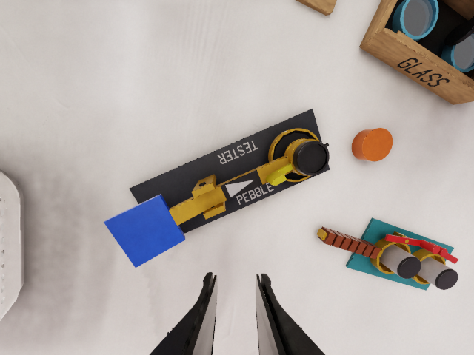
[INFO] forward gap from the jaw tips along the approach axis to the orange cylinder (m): 0.073
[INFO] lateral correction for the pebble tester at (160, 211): left
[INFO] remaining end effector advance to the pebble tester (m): 0.022
